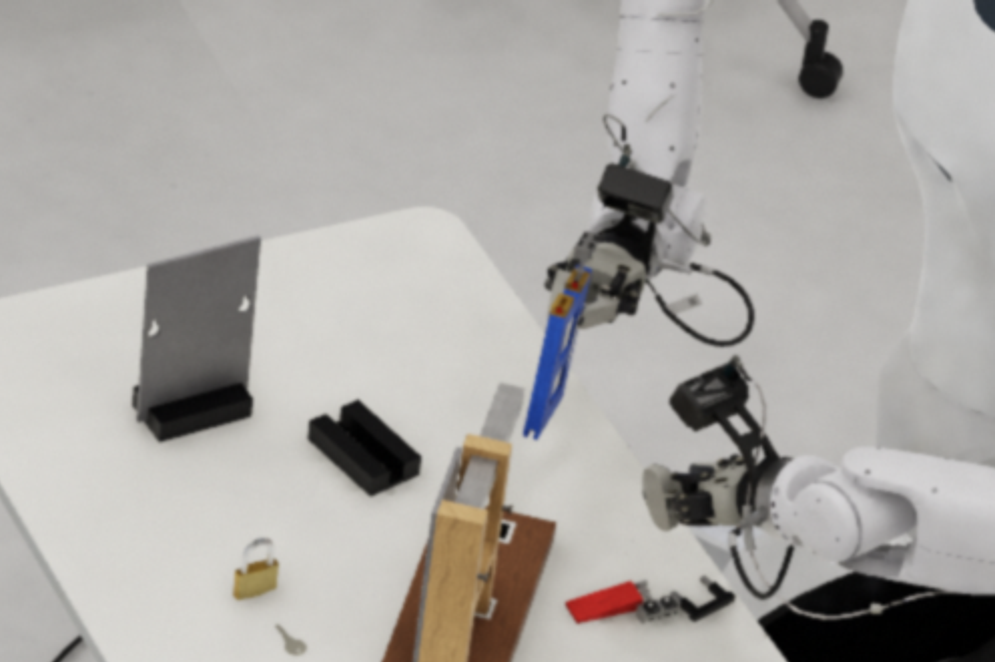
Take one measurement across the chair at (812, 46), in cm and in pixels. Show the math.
Real size ≈ 12.5 cm
Edge pixels: (802, 6), (826, 97)
Size in pixels = sqrt((826 - 802)^2 + (97 - 6)^2) = 94 px
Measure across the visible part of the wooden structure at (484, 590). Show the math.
Real size ≈ 11.2 cm
Edge pixels: (417, 568), (531, 606)
Size in pixels = sqrt((531 - 417)^2 + (606 - 568)^2) = 120 px
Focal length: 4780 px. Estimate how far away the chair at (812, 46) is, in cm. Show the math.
Depth = focal length * real size / size in pixels = 4780 * 12.5 / 94 = 635.6 cm
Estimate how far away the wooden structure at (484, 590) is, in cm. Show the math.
Depth = focal length * real size / size in pixels = 4780 * 11.2 / 120 = 446.1 cm
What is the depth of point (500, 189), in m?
5.934
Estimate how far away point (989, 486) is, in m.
4.166
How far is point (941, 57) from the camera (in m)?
4.286
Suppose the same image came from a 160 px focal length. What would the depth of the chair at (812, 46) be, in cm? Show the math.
Depth = focal length * real size / size in pixels = 160 * 12.5 / 94 = 21.3 cm
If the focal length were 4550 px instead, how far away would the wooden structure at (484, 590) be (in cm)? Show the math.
Depth = focal length * real size / size in pixels = 4550 * 11.2 / 120 = 424.7 cm
